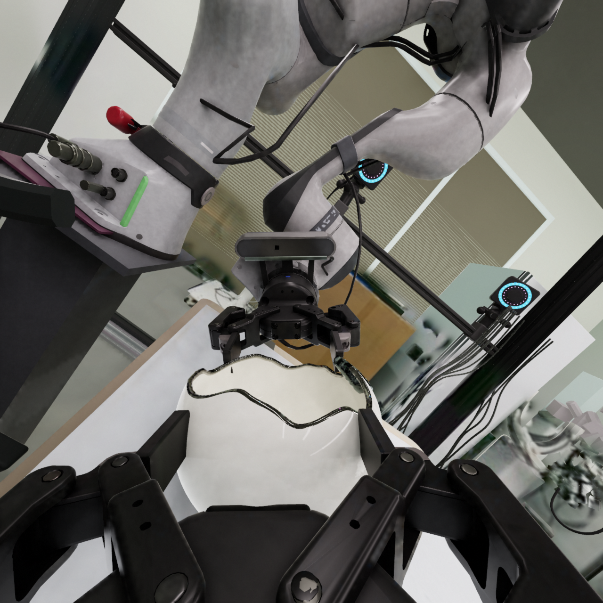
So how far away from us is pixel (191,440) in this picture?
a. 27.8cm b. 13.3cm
b

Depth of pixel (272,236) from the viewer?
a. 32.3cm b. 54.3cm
a

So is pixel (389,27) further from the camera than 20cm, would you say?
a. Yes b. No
a

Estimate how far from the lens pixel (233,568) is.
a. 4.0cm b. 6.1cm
b

